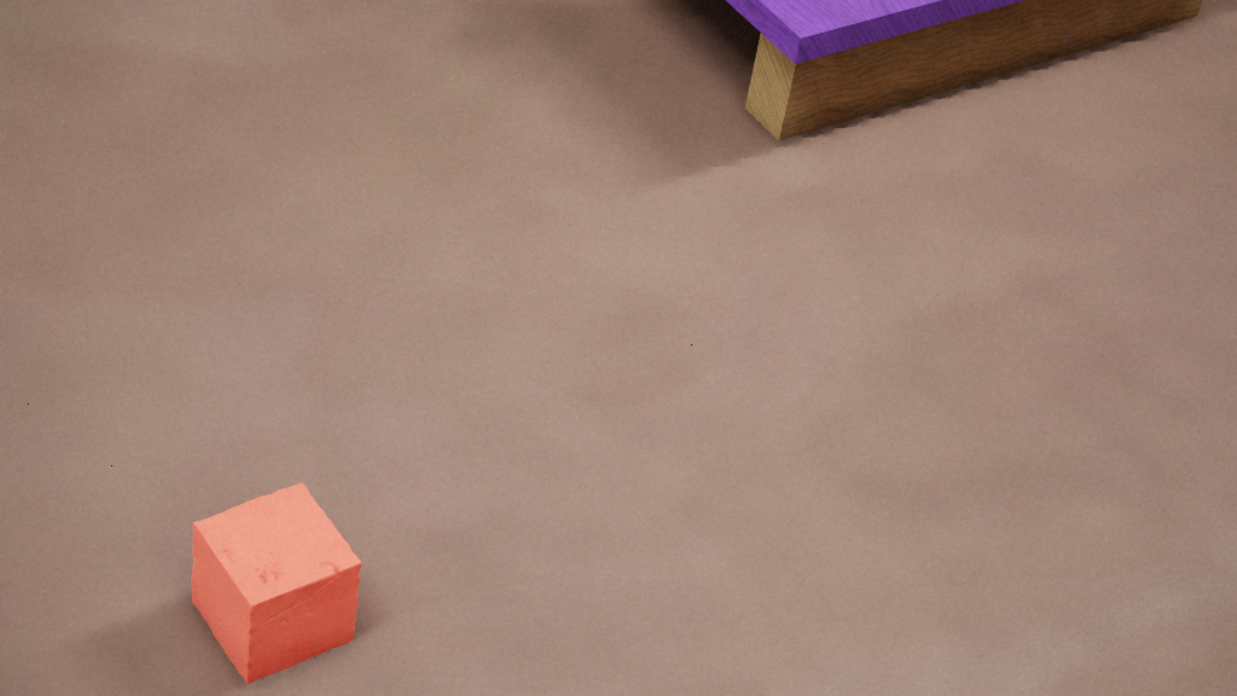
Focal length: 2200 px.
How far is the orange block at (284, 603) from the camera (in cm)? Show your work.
Actual span ≈ 8.4 cm
Opposite edges: (245, 502), (307, 659)
Span in pixels = √((307 − 245)² + (659 − 502)²) = 169 px
Distance from the camera = focal length × actual span ÷ span in pixels = 2200 × 8.4 ÷ 169 = 109.3 cm
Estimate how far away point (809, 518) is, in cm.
121.3
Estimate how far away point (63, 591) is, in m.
1.105
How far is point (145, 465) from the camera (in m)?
1.177
